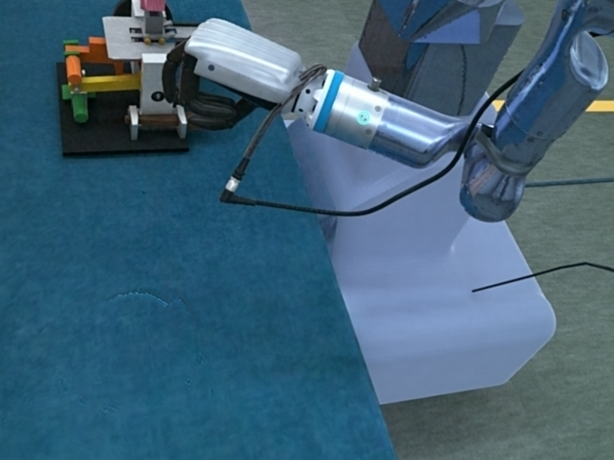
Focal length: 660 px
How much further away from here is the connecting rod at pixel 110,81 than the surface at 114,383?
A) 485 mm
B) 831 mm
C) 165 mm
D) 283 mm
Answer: C
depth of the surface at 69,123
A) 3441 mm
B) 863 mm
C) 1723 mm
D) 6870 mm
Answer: B
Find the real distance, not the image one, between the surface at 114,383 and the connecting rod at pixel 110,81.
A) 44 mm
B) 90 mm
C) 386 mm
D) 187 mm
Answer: C
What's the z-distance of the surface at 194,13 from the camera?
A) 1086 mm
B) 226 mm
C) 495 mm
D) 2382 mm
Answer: A
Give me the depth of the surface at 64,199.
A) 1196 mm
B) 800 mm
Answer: B
